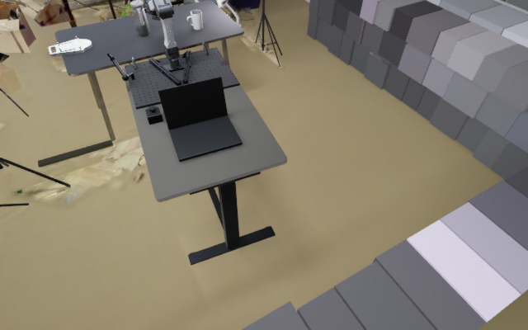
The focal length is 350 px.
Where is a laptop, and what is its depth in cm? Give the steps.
Location: (208, 115)
Edges: (190, 83), (210, 153)
Apparent size = √((210 - 190)² + (153 - 83)²) = 73 px
True size ≈ 38.6 cm
Distance = focal length · true size / apparent size = 350 · 38.6 / 73 = 185.1 cm
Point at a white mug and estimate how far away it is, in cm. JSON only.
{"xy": [195, 18], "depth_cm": 264.5}
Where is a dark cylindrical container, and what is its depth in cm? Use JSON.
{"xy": [143, 26], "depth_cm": 257.8}
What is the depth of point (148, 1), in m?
2.268
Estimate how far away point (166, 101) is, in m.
1.838
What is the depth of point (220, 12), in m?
2.936
